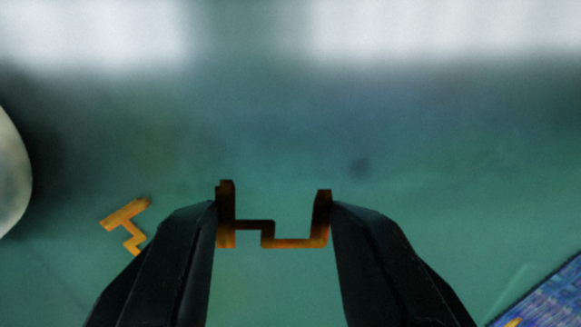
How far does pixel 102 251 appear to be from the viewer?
15.2 centimetres

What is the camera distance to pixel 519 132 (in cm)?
14.2

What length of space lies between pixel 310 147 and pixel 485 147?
7.4cm

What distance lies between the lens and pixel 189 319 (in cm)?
6.1

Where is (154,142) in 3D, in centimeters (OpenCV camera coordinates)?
(-5.2, -0.8, 13.2)

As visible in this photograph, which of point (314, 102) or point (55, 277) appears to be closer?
point (314, 102)

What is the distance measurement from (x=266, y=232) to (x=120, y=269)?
0.091 m

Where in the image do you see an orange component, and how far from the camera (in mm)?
[110, 222], 144 mm

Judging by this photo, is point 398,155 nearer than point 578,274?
Yes

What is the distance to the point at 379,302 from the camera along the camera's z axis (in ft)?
0.210

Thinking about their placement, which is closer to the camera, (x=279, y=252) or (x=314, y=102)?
(x=314, y=102)

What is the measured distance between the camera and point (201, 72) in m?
0.122

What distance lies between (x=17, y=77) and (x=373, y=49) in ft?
0.405

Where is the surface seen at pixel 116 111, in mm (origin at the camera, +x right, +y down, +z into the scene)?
(-63, -19, 126)

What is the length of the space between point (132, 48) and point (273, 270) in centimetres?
11.1

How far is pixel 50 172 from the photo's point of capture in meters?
0.134

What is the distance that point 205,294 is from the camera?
0.080 metres

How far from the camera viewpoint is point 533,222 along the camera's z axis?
0.538 ft
